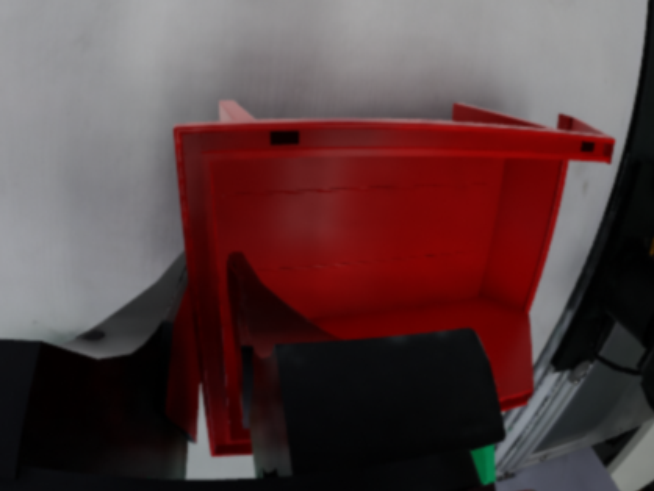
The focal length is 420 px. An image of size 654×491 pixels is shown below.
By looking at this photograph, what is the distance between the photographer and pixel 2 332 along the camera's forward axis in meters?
0.207

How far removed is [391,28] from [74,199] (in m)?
0.183

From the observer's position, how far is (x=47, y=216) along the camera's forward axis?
0.184 m

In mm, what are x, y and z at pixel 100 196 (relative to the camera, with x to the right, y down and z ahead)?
(-113, -25, 188)

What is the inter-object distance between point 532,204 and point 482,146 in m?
0.112

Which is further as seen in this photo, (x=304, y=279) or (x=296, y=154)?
(x=304, y=279)

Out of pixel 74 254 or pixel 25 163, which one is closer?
pixel 25 163

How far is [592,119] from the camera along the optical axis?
24.3 cm

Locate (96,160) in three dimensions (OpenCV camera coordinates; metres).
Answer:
(-0.111, -0.042, 0.179)

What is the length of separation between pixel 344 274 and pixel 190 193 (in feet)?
0.389

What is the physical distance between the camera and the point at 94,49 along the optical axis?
15.5cm

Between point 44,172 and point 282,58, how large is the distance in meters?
0.132

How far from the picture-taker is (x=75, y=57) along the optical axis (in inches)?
6.07

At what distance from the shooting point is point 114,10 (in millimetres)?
150

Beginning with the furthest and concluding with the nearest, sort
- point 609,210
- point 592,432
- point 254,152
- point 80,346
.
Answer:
point 592,432, point 609,210, point 254,152, point 80,346

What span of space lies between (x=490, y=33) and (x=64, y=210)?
0.814ft

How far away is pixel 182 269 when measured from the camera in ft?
0.376

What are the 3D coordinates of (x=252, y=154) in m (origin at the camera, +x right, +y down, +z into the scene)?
(-0.017, -0.022, 0.096)

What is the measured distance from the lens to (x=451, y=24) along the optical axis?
19.3 cm

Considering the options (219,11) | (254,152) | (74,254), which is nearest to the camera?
(254,152)

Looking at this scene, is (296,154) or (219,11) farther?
(219,11)

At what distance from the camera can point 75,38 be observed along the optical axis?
150 millimetres

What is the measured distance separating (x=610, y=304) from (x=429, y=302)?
0.198 m
